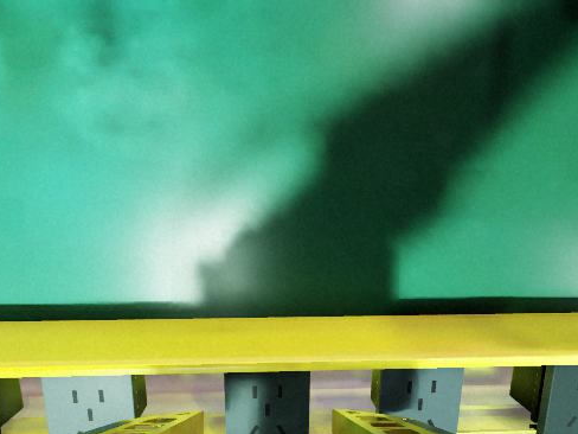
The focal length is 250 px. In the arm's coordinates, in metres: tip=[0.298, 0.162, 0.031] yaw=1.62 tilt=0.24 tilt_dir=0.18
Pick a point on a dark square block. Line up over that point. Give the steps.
Dark square block: at (569, 393)
Where the gripper would land: (268, 414)
Gap right in the picture ≈ 0.157 m
Gap up in the picture ≈ 0.007 m
Picture right, in the arm's axes = (cos(yaw), sin(yaw)) = (cos(1.62), sin(1.62)) = (-0.049, 0.999)
Picture up, in the arm's axes = (-sin(yaw), cos(yaw)) = (-0.999, -0.049)
Move = gap right × picture right + gap up × picture up = 0.157 × (-0.049, 0.999) + 0.007 × (-0.999, -0.049) = (-0.015, 0.157) m
Target = tip + move = (0.298, 0.162) + (-0.015, 0.157) = (0.283, 0.319) m
Length of the move = √((-0.015)² + 0.157²) = 0.158 m
Lined up before the move (within 0.02 m)? 0.158 ≥ 0.02, so no
